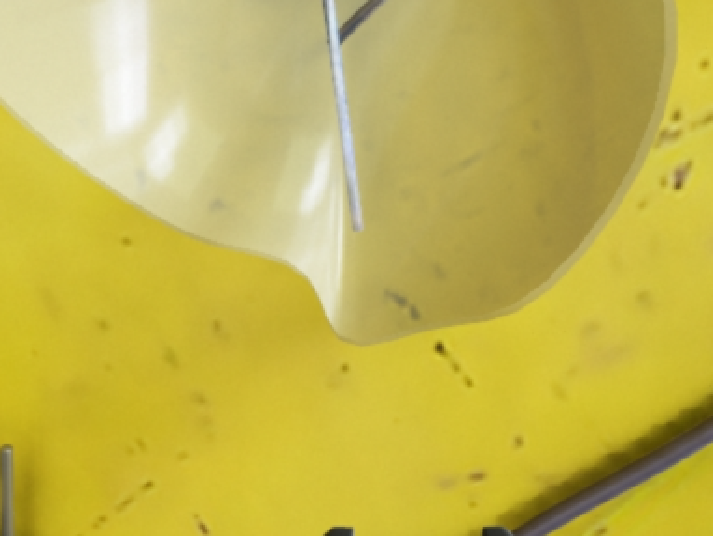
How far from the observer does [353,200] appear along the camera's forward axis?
161mm

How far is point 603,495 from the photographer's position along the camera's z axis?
183 millimetres

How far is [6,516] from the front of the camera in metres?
0.222

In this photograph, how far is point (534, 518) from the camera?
0.629ft

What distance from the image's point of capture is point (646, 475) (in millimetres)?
179

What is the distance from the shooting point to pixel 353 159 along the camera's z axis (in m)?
0.160

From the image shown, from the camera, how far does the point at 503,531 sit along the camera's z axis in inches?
3.84

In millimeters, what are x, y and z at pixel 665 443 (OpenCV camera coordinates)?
(69, 39, 178)

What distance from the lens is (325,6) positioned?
15.1cm

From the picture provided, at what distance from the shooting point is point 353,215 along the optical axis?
0.163m
